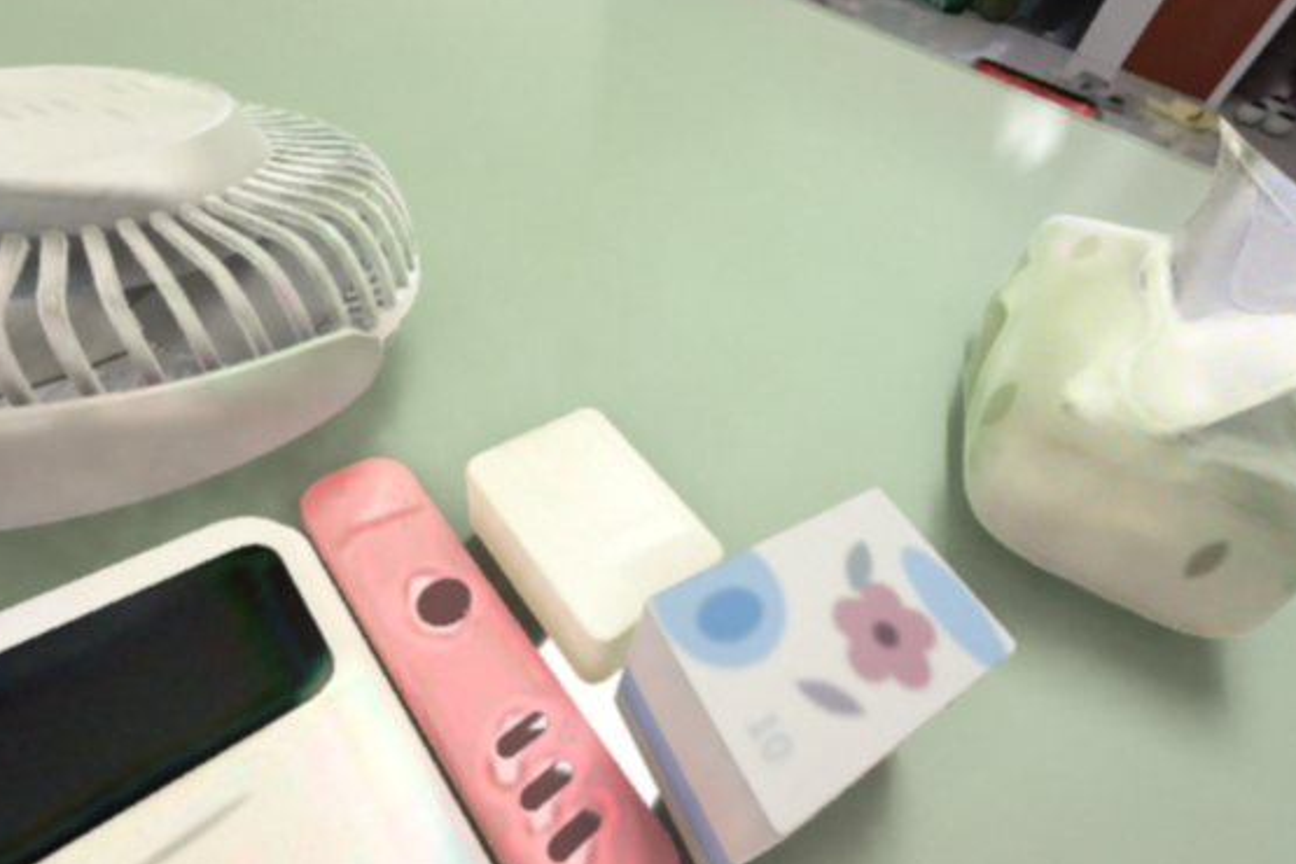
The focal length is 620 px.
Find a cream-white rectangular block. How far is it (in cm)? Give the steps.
Position in the image: (589, 575)
Edge pixels: (517, 590), (651, 468)
Span in pixels = sqrt((651 - 517)^2 + (590 - 468)^2) = 181 px
Real span ≈ 4.6 cm
Depth = focal length * real span / span in pixels = 620 * 4.6 / 181 = 15.8 cm
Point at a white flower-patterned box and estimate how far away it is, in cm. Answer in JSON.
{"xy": [771, 697], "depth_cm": 10.8}
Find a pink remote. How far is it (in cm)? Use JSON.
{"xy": [405, 605], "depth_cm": 14.9}
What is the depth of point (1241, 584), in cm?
17.8
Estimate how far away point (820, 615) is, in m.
0.121
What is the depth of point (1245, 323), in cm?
17.6
